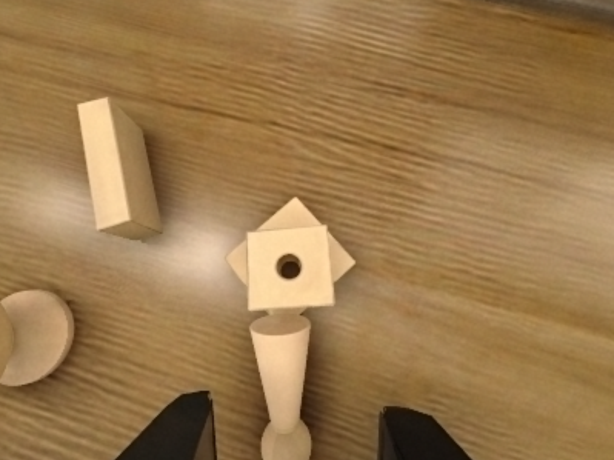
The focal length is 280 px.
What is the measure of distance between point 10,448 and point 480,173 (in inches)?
10.20

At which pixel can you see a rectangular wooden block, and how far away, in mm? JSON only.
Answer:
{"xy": [105, 120], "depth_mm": 122}

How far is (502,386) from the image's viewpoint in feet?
0.441

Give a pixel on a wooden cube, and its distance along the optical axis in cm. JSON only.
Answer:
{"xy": [266, 271], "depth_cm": 10.2}

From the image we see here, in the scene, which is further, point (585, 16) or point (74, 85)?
point (585, 16)

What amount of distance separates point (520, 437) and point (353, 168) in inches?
5.72

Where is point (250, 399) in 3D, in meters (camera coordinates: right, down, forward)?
(-0.026, 0.077, 0.129)

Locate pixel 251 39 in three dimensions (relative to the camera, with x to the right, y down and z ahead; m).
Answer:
(-0.033, -0.113, 0.166)

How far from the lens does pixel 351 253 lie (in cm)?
14.4

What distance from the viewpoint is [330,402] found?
13.0cm

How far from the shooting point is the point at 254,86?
16.0 centimetres

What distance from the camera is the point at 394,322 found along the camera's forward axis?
0.453 ft

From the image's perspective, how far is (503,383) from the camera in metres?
0.135

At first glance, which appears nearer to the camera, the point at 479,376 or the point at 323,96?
the point at 479,376

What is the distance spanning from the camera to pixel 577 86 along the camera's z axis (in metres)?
0.167

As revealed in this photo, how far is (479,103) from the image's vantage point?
0.162 m

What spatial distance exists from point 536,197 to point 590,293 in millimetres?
52

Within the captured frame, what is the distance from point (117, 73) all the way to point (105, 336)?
0.144m

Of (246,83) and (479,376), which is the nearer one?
(479,376)
